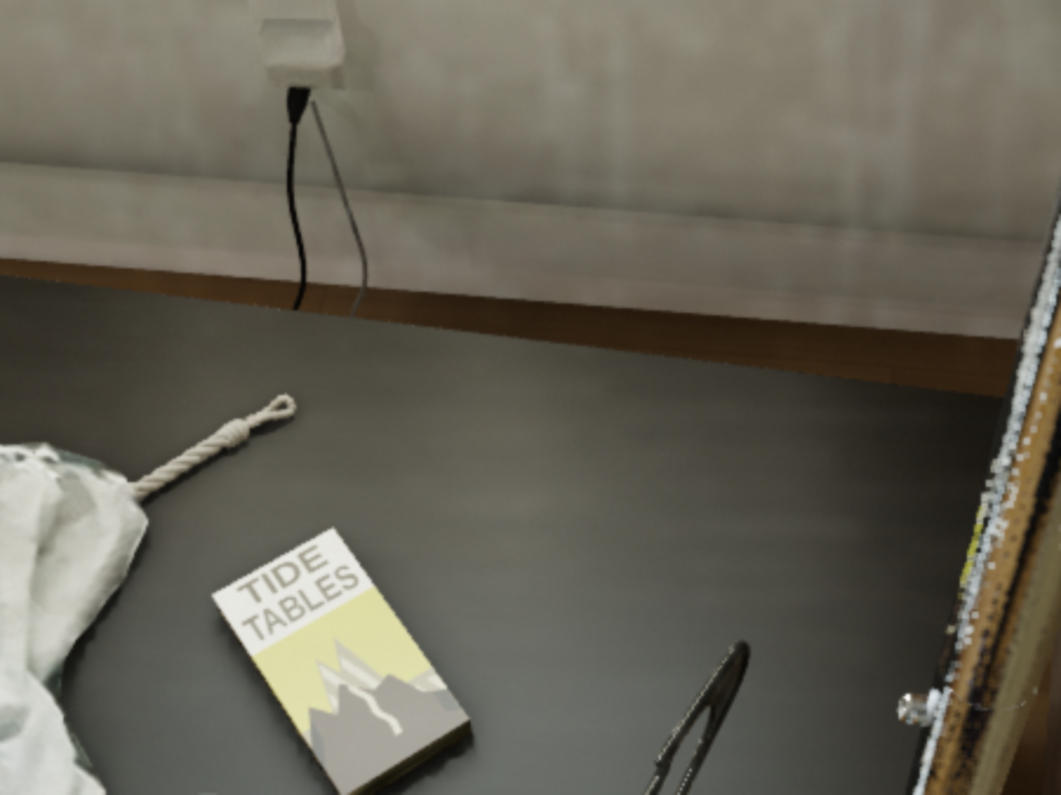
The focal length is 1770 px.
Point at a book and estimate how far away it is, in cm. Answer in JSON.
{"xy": [356, 685], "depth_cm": 112.2}
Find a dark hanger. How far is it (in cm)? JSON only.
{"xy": [725, 680], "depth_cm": 87.2}
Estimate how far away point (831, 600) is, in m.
1.183
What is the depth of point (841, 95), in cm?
163.4
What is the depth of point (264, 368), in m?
1.292
